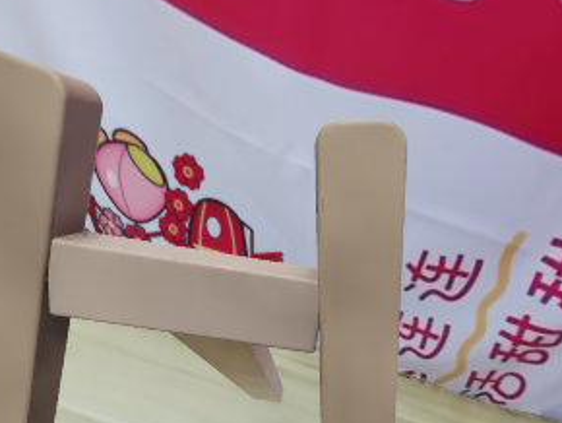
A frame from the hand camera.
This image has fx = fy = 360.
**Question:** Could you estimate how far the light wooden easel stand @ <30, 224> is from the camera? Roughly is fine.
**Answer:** 3 inches.

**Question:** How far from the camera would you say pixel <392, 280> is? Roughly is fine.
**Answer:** About 3 inches from the camera.

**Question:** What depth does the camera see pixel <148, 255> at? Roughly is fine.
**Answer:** 3 inches from the camera.

